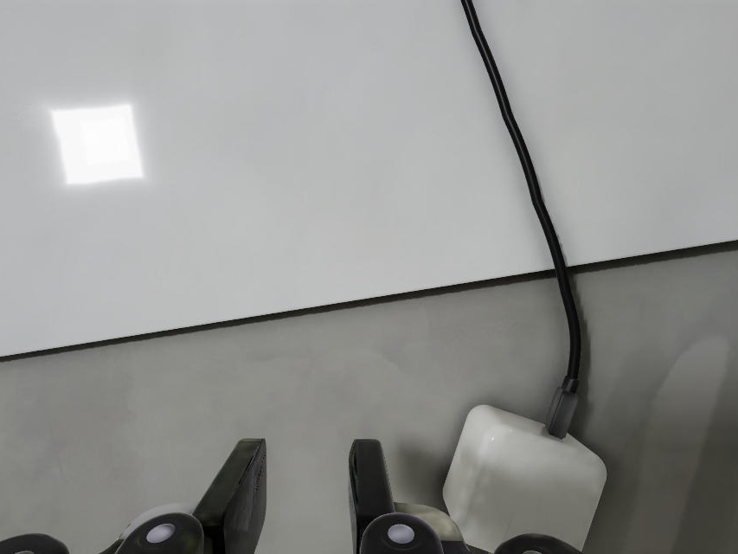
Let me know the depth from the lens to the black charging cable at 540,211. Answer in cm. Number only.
15.6
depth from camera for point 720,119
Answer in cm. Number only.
16.2
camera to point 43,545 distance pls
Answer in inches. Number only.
2.3
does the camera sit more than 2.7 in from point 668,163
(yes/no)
yes
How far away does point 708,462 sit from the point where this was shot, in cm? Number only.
17.2
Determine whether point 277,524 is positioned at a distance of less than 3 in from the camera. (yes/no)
no
